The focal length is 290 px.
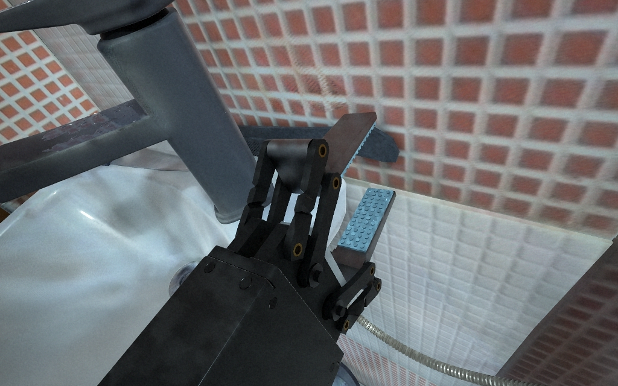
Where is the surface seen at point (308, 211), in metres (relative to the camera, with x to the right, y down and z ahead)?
(0.000, 0.008, 0.129)

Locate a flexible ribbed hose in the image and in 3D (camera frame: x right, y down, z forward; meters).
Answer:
(463, 373), at (0.201, 0.235, 0.373)

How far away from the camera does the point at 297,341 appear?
0.125m

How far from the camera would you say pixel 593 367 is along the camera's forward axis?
28.1 cm

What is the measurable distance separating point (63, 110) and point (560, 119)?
61.7 cm

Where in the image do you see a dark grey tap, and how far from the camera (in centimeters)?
(160,81), 18.1 centimeters

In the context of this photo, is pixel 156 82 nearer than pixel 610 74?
No

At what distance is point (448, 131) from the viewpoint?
18.9 cm

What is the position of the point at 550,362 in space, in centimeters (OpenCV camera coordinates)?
(26.4, 18.6, 31.4)

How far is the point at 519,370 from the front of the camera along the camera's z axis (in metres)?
0.362

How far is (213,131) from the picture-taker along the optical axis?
0.214 meters

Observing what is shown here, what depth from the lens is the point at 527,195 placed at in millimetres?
191

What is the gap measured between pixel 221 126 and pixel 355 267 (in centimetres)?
14.1

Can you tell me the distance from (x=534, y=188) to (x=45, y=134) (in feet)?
1.131

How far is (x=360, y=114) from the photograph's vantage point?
18.8 cm

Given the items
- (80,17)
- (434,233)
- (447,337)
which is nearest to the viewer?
(80,17)

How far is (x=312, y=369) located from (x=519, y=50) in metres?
0.185

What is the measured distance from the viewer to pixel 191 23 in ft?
0.799
